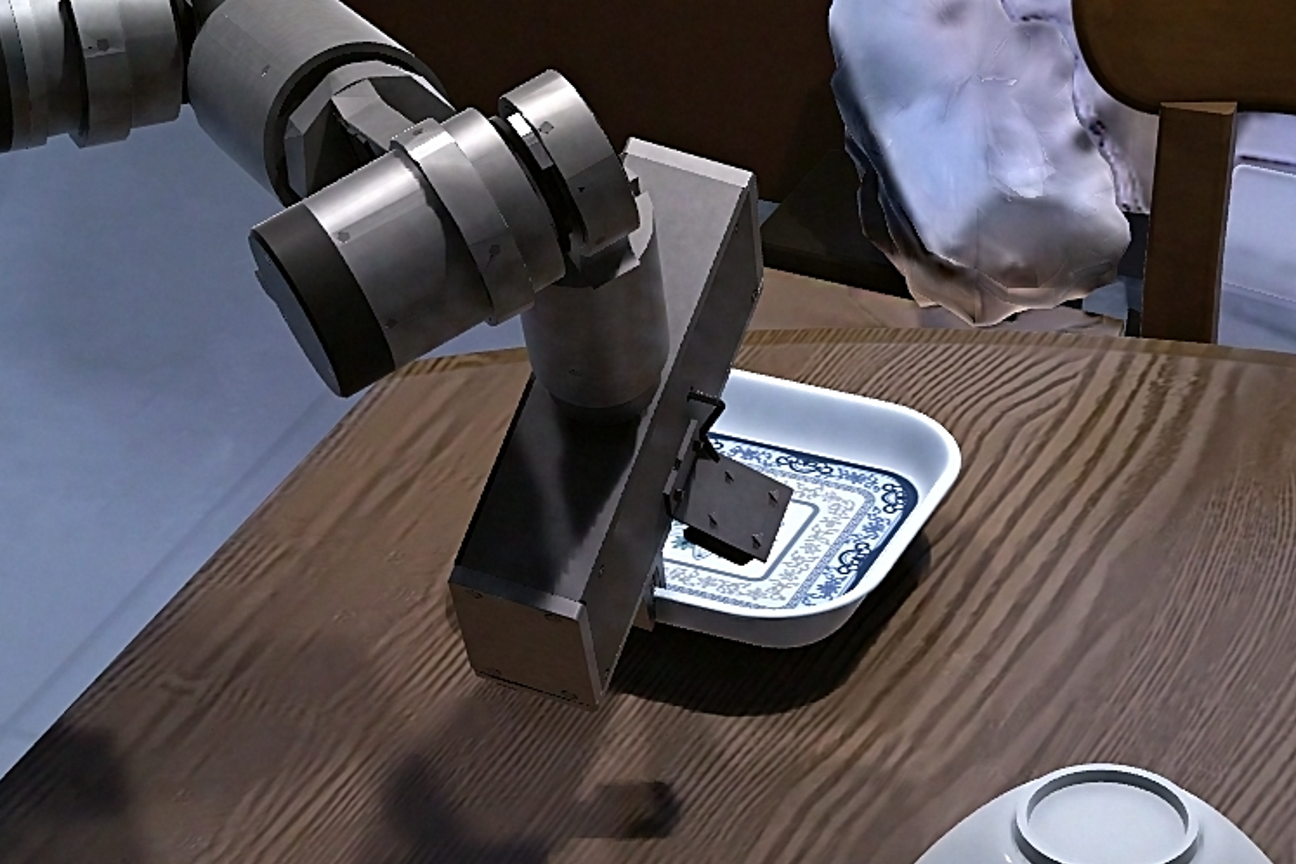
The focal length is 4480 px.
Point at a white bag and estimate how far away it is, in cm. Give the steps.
Location: (1012, 141)
Endpoints: (859, 174), (1080, 126)
Size in pixels = √((1080 − 859)² + (174 − 126)²) = 226 px
Physical size ≈ 15.8 cm
Depth = focal length × physical size ÷ size in pixels = 4480 × 15.8 ÷ 226 = 313.2 cm
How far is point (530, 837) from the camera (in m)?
1.48
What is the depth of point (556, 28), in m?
3.36
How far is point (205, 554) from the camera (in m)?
2.96
